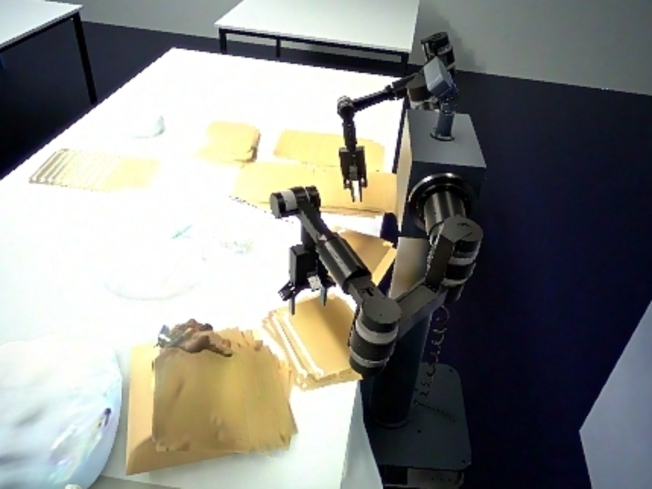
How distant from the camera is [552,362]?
268.5cm

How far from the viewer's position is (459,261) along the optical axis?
111.0 centimetres

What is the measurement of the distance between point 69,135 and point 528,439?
8.010 feet

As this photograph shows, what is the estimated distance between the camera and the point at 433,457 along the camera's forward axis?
1946 millimetres

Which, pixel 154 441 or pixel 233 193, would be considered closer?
pixel 154 441

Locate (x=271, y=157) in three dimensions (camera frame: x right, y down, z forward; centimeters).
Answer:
(-24.7, -39.9, 253.1)

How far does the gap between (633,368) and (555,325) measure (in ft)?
3.070

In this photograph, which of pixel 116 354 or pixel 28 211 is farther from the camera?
pixel 28 211

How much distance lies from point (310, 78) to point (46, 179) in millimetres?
1659

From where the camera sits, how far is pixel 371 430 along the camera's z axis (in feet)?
6.641

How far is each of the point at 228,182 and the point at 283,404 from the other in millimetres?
1141

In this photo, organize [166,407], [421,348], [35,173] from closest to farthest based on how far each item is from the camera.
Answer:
[166,407] → [421,348] → [35,173]

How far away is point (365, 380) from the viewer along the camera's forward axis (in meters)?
2.205

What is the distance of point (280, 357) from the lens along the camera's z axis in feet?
5.240

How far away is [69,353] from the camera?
1495mm

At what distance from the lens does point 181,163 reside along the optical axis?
96.07 inches

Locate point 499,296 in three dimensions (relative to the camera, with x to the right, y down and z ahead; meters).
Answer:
(0.973, 0.293, 3.051)
